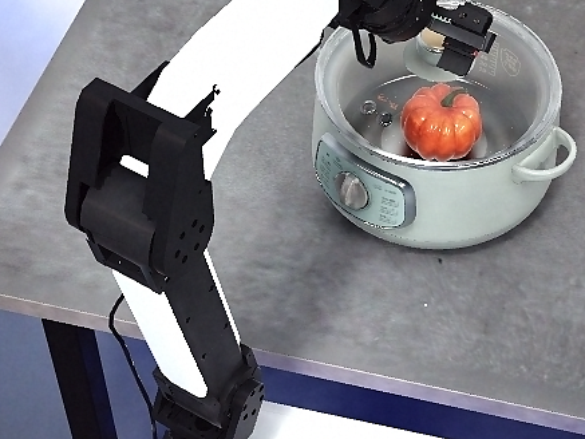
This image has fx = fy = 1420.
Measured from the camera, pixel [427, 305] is 137 cm away.
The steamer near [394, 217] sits 135 cm from the camera.
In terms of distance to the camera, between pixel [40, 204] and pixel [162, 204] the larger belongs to pixel [40, 204].
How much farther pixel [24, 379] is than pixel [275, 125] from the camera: 70 cm.
